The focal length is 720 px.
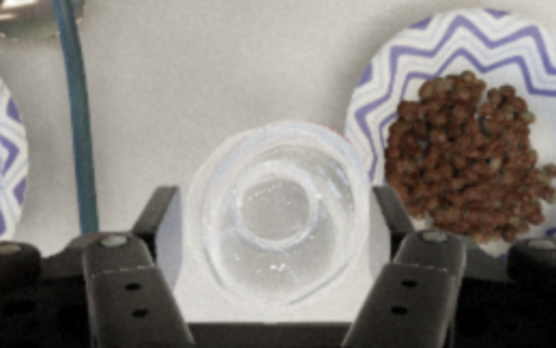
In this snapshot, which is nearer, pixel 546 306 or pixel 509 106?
pixel 546 306

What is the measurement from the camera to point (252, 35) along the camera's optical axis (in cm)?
40.4

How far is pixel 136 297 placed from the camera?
0.105 m

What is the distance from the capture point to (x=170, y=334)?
0.095m

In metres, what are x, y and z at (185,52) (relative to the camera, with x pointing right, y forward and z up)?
(-0.052, 0.403, 0.069)

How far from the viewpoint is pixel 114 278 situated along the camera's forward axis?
0.366 feet

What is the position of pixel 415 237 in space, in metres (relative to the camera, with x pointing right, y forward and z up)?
(0.026, 0.137, -0.012)

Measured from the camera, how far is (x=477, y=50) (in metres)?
0.382

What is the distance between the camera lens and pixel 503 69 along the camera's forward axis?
390mm

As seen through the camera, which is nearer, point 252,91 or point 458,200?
point 458,200

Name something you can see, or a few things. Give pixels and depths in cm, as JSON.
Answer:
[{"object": "coffee beans", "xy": [439, 145], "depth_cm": 38.2}, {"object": "clear plastic water bottle", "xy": [280, 254], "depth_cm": 20.9}]

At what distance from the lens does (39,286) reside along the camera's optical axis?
131 millimetres

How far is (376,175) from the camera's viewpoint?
0.365 metres

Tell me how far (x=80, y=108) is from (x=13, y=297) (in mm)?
243

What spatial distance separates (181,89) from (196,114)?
0.017 meters

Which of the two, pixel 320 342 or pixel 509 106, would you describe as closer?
pixel 320 342

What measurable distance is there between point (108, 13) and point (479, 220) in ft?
0.772

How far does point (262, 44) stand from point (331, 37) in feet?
0.129
